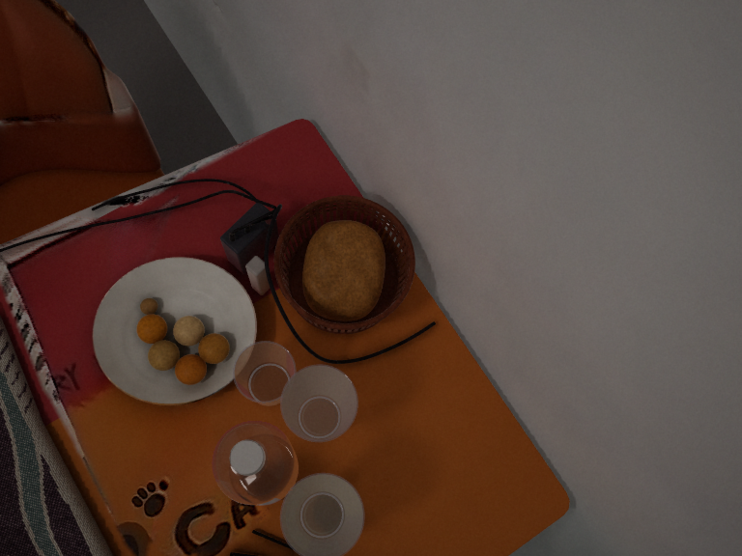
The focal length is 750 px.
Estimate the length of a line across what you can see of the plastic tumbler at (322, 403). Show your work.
Actual size ~ 8.5 cm
Edges: (280, 403), (358, 403)
Size in pixels = 358 - 280 = 78 px
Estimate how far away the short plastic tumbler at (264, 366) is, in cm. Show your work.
Actual size ~ 7.2 cm
Edges: (248, 399), (277, 343)
Size in pixels = sqrt((277 - 248)**2 + (399 - 343)**2) = 63 px
Depth = focal length * actual size / size in pixels = 750 * 7.2 / 63 = 85.7 cm
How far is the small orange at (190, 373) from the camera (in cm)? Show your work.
Actual size ~ 3.7 cm
Edges: (190, 354), (190, 385)
Size in pixels = 385 - 354 = 31 px
Depth = focal length * actual size / size in pixels = 750 * 3.7 / 31 = 89.5 cm
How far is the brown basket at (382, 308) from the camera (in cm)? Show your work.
Actual size ~ 17.2 cm
Edges: (298, 211), (391, 313)
Size in pixels = sqrt((391 - 298)**2 + (313 - 211)**2) = 138 px
Depth = focal length * actual size / size in pixels = 750 * 17.2 / 138 = 93.5 cm
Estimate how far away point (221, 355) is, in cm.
91.9
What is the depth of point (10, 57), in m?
1.02
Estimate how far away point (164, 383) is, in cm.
92.6
